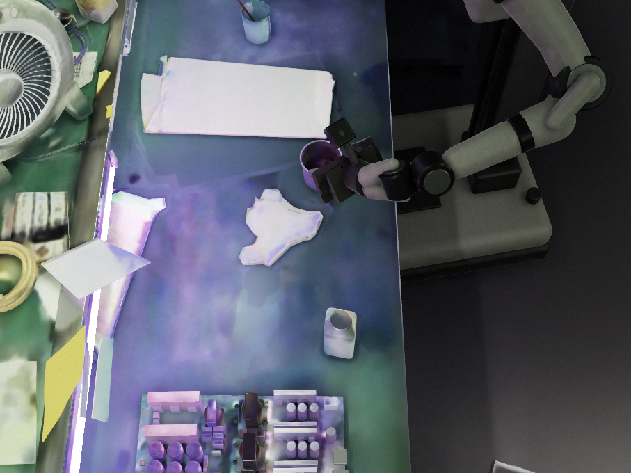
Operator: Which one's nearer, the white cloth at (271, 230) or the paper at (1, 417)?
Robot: The paper.
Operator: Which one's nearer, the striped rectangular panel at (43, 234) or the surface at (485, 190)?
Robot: The striped rectangular panel at (43, 234).
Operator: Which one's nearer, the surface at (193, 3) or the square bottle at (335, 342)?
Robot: The square bottle at (335, 342).
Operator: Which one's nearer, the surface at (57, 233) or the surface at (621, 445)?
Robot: The surface at (57, 233).
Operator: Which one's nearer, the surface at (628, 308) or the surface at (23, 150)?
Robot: The surface at (23, 150).
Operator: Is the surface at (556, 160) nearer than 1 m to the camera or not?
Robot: No.
